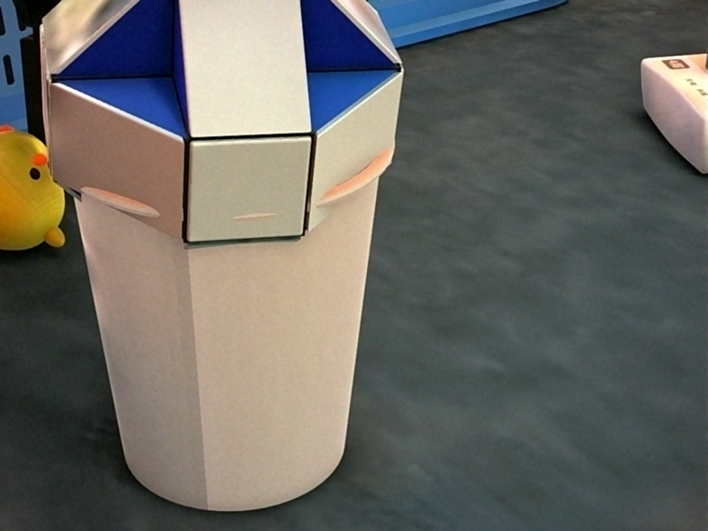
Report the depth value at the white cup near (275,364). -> 30.2 cm
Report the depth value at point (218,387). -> 30.3 cm
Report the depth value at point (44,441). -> 34.5 cm
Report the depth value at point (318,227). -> 28.8 cm
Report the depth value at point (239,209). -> 27.5 cm
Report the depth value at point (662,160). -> 48.6 cm
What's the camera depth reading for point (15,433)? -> 34.8 cm
